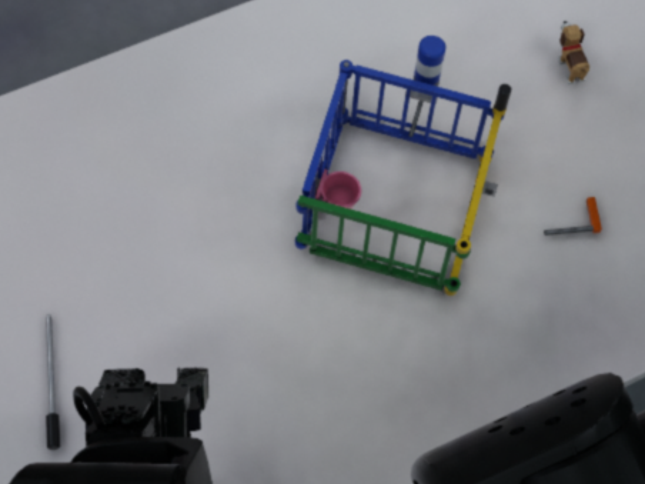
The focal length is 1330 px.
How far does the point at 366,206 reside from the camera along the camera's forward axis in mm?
1449

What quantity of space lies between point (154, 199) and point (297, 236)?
167 mm

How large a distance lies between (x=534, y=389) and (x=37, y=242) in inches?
21.31

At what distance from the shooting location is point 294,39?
5.065 ft

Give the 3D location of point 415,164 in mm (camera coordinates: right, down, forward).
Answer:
(103, -85, 1475)

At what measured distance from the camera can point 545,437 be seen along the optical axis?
614 mm

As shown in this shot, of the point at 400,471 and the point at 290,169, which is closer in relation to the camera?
the point at 400,471

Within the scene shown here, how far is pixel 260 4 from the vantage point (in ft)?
5.130

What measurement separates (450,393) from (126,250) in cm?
37.2

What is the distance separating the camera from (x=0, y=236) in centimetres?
141.9

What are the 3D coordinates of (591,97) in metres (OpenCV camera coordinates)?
(0.308, -0.165, 1.522)

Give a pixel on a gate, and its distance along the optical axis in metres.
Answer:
(473, 209), 1.324 metres

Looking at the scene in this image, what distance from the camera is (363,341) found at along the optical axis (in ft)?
4.522

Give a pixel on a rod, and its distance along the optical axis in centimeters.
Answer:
(52, 436), 130.9 centimeters

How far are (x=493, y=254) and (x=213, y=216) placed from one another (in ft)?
0.995

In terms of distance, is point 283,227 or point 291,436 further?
point 283,227

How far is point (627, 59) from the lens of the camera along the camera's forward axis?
1.548m

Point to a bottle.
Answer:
(434, 54)

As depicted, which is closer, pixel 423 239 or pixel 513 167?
pixel 423 239

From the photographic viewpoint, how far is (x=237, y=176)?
4.792 feet

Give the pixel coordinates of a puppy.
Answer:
[574,47]
